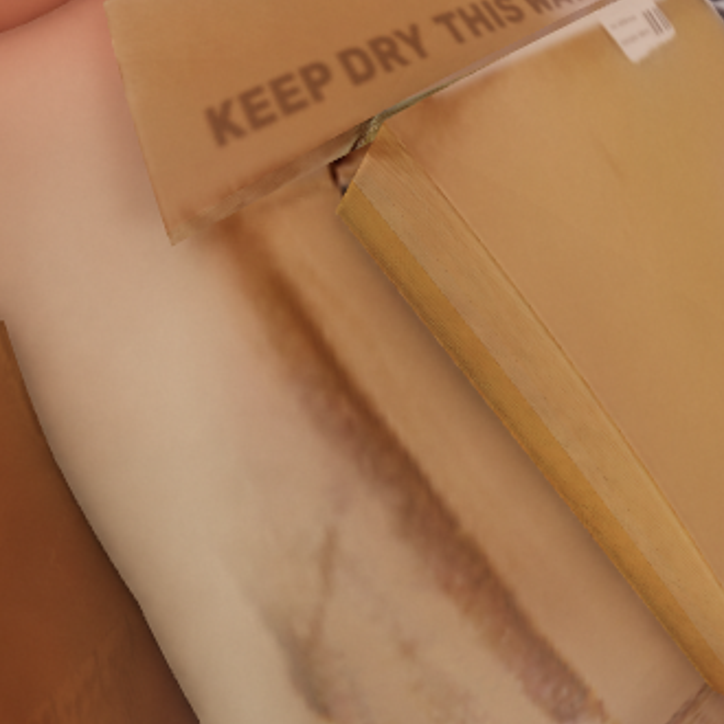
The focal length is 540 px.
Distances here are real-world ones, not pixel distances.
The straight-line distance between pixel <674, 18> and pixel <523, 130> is 15.1 centimetres.
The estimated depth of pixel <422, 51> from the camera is 17.6 centimetres.
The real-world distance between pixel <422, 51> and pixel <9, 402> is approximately 20.1 centimetres.
